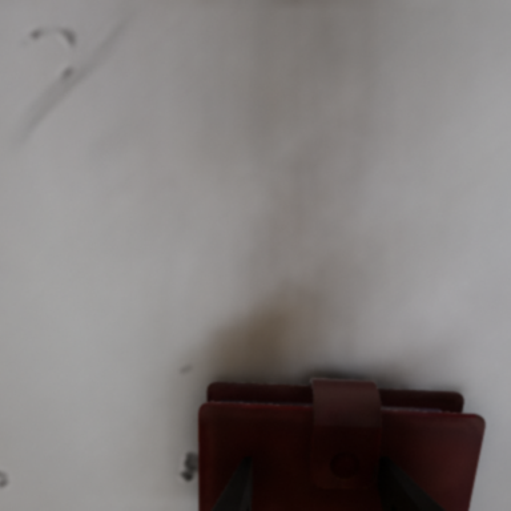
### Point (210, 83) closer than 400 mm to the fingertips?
yes

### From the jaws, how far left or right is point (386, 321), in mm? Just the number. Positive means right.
29

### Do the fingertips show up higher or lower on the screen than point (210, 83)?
lower

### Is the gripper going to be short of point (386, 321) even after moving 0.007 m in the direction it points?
yes

